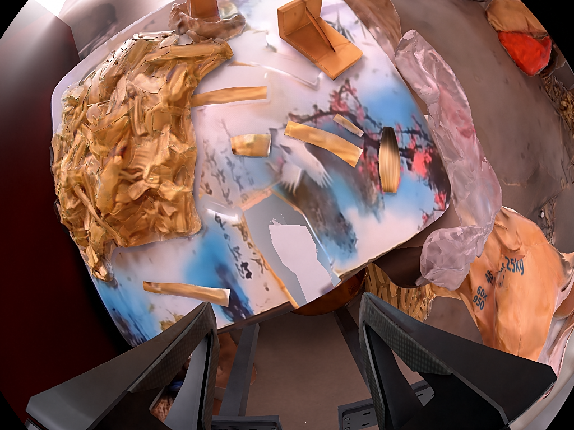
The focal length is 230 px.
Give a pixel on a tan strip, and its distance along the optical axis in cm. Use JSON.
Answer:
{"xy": [226, 95], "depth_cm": 27.9}

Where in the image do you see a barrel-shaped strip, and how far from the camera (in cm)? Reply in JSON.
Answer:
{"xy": [392, 162], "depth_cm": 28.6}

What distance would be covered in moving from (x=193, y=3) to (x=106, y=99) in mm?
200

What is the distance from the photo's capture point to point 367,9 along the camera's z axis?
45.7 cm

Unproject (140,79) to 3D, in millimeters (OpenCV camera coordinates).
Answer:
(-204, -190, 240)

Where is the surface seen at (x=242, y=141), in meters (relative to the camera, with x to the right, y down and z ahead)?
(-0.057, -0.094, 0.281)

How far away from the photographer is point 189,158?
276 mm

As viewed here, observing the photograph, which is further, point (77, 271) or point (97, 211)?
point (77, 271)

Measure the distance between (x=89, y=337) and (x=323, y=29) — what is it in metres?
0.605

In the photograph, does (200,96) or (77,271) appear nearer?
(200,96)

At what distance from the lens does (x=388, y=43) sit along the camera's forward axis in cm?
47.3

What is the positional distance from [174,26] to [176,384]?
95.8cm

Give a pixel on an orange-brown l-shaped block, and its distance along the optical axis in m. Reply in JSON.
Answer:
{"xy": [332, 46], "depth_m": 0.260}

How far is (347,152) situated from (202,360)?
27.8cm

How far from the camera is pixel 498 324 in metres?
0.281

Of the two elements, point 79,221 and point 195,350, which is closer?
point 195,350

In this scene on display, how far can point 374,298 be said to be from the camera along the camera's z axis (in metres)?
0.085

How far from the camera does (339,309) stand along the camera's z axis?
2.450 feet

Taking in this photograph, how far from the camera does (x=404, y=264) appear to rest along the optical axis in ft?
1.037

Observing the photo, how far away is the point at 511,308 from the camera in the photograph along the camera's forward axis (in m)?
0.272

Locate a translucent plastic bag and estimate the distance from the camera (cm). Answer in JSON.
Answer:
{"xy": [441, 249], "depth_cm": 27.2}
